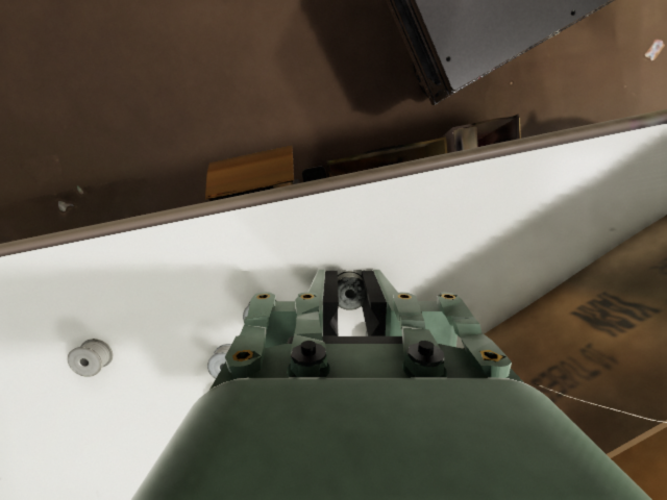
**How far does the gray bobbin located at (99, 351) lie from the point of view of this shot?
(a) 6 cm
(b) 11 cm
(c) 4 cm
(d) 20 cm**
(d)

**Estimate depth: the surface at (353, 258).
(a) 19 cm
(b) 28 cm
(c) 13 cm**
(a)

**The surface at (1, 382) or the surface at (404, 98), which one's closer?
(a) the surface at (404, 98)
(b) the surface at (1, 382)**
(b)

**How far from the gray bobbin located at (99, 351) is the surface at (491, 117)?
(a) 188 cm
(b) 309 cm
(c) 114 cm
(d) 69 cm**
(c)

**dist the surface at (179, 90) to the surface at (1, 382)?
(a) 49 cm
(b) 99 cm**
(b)

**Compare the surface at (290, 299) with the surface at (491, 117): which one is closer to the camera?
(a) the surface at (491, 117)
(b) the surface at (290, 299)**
(b)

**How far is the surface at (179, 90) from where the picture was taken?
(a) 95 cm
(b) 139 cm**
(a)

